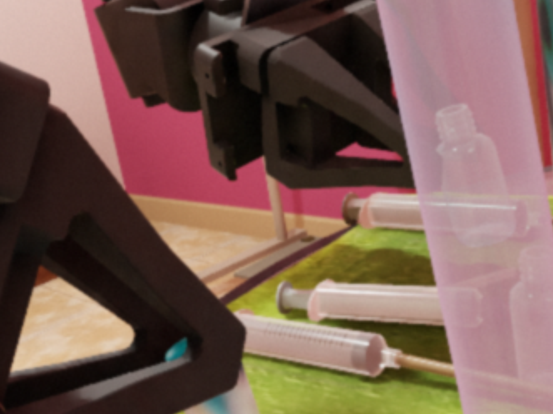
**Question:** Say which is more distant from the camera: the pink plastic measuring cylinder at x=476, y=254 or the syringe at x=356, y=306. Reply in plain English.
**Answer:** The syringe is more distant.

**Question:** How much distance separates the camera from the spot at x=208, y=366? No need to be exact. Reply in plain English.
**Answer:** It's roughly 16 cm from the lens.

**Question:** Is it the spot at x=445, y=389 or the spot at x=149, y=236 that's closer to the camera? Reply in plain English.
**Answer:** It looks like the spot at x=149, y=236 is nearer.

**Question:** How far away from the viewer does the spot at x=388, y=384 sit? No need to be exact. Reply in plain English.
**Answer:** 29 cm from the camera.

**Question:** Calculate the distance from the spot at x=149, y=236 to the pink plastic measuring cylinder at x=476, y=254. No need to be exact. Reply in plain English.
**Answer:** I'd say 6 cm.

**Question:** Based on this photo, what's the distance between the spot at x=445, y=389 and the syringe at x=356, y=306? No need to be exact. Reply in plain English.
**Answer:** Looks like 7 cm.

